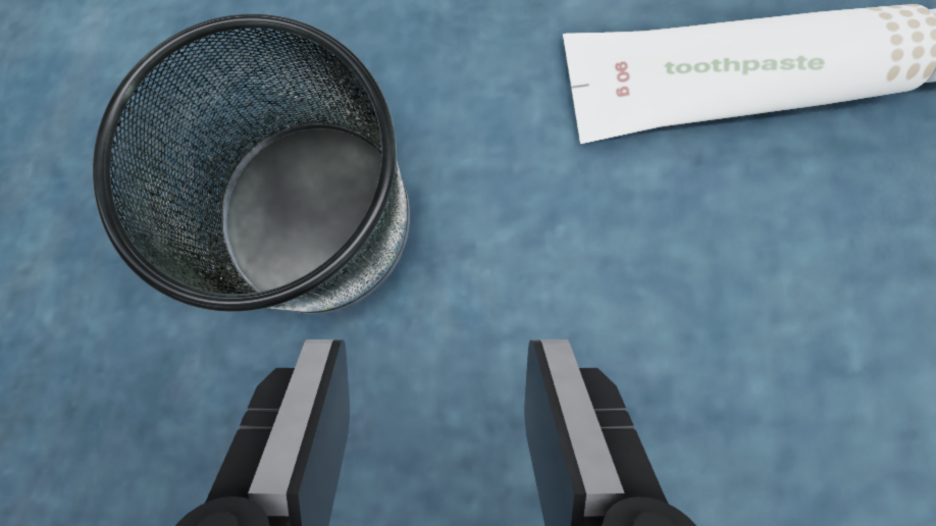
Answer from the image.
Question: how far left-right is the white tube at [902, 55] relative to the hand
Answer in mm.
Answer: Roughly 192 mm right for the white tube at [902, 55].

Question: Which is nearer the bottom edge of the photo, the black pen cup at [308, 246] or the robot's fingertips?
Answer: The robot's fingertips are closer to the bottom edge than the black pen cup at [308, 246].

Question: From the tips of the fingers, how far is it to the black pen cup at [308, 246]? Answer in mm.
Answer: I estimate 162 mm.

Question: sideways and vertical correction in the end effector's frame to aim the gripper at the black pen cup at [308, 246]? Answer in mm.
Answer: The alignment correction needed for the black pen cup at [308, 246] in the end effector's frame is 56 mm left and 42 mm down.

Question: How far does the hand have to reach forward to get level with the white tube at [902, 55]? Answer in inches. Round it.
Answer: Estimated 7 in.

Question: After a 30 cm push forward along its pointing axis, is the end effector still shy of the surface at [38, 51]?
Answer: no

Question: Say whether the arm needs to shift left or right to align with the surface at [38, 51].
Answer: Left, I think.

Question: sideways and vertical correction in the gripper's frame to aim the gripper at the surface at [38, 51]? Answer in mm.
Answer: The alignment correction needed for the surface at [38, 51] in the gripper's frame is 191 mm left and 32 mm up.

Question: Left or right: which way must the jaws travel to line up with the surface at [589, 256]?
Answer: The surface at [589, 256]? right.

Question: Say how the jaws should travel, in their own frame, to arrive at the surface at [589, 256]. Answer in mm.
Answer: The hand-frame displacement from the fingertips to the surface at [589, 256] is 66 mm right, 47 mm down and 147 mm forward.

